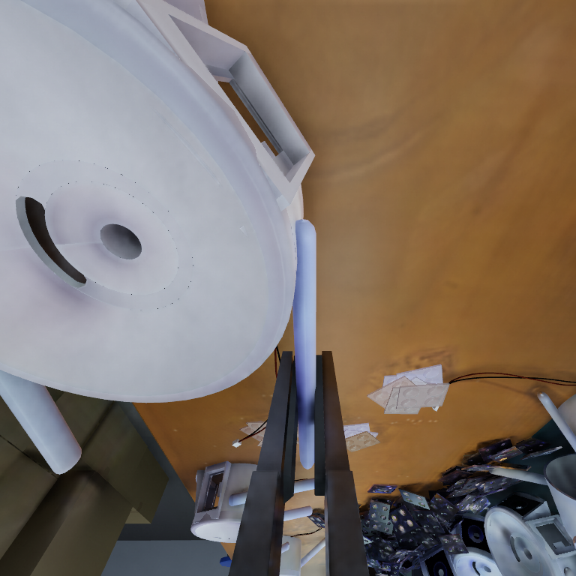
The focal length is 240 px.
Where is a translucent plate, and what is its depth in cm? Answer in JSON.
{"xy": [430, 394], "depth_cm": 17.8}
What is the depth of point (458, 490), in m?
0.319
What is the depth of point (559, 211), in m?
0.129
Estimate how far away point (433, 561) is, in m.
0.406
